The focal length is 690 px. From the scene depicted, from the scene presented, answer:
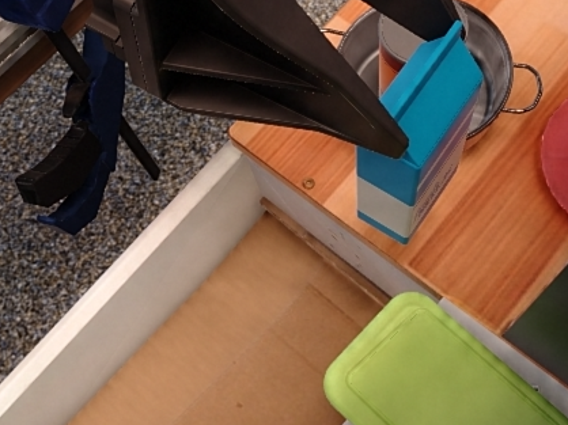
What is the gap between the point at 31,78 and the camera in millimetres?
1097

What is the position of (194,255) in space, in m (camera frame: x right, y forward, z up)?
(-0.058, 0.454, -0.029)

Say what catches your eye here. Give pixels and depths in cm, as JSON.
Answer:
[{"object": "green tray", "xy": [406, 353], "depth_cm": 34.3}]

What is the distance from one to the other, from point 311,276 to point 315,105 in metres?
0.281

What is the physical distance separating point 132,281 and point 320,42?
256mm

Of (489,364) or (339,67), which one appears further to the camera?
(489,364)

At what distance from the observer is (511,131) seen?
0.391 m

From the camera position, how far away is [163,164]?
101.5 cm

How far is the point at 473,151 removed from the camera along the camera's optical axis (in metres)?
0.389

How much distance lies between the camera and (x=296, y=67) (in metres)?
0.199

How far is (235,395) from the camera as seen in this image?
1.501 feet

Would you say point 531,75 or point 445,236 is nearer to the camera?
point 445,236

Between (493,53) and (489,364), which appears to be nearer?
(489,364)

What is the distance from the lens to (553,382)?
0.337 meters

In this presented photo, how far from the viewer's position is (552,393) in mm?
336

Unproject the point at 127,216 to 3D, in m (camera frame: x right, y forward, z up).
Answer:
(-0.220, 0.992, -0.006)

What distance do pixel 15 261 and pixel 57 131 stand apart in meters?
0.205

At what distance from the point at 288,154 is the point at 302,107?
0.183m
